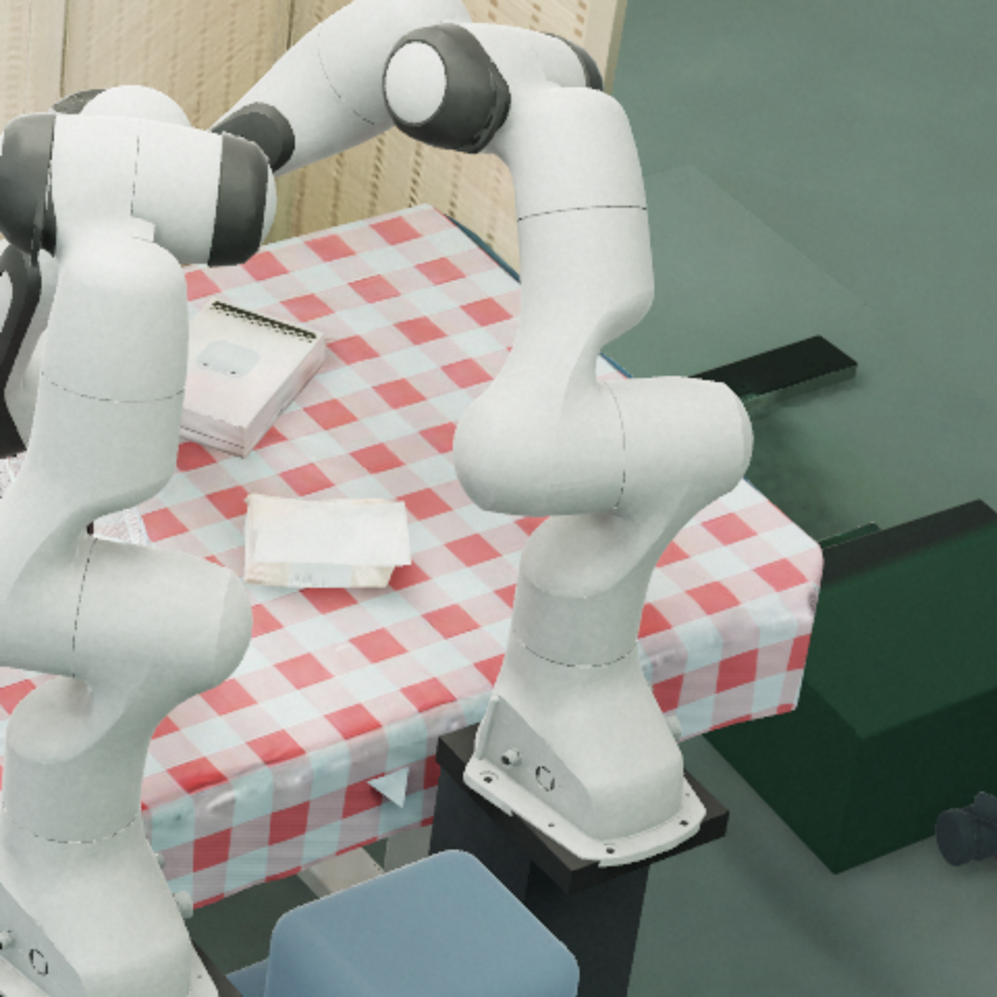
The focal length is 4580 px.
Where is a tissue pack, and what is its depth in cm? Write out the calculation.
Position in the image: (306, 528)
Endpoints: (257, 538), (408, 534)
Span in pixels = sqrt((408 - 257)^2 + (538 - 534)^2) = 151 px
Physical span: about 13.7 cm
Distance from the camera = focal length * physical span / span in pixels = 4580 * 13.7 / 151 = 415.5 cm
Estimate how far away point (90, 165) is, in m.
3.46
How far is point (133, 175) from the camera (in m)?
3.46
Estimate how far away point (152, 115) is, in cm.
357.5
